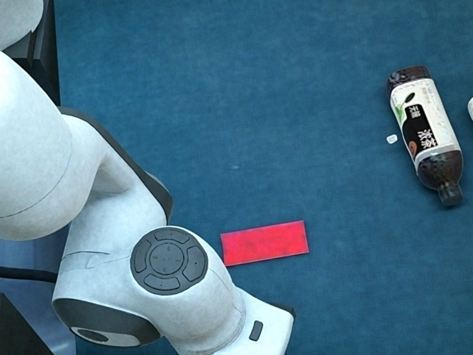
- Looking at the picture, what's the actual width of the dark brown bottle at [438, 138]? Tell me briefly.
- Edge to edge, the dark brown bottle at [438, 138] spans 6cm.
- How long does the red paper strip at [266, 244] measure from end to end? Answer in a sentence.
- At full length, the red paper strip at [266, 244] measures close to 11cm.
- How long is the dark brown bottle at [438, 138], measured along its longest visible side? Answer in a sentence.
- The true length of the dark brown bottle at [438, 138], not its pixel size, is 17cm.
- Tell me how far it is between the dark brown bottle at [438, 138] and the red paper strip at [266, 244]. Answer in a sentence.
- The straight-line distance between the dark brown bottle at [438, 138] and the red paper strip at [266, 244] is 26cm.
